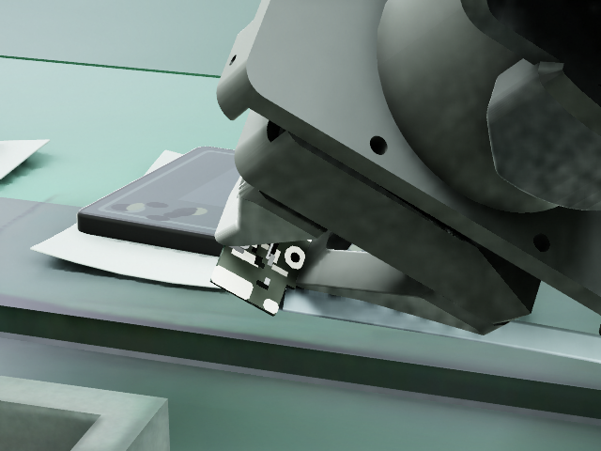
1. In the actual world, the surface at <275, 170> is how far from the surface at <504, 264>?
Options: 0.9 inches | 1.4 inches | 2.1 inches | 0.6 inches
2.1 inches
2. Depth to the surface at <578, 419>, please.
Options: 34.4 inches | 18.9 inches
34.4 inches
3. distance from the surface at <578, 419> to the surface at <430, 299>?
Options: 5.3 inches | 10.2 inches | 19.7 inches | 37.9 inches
19.7 inches
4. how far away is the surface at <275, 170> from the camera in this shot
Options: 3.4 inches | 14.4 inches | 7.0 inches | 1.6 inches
14.4 inches
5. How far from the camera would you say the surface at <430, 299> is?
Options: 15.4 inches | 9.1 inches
15.4 inches
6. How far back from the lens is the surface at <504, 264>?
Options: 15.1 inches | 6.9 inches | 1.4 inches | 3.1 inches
15.1 inches
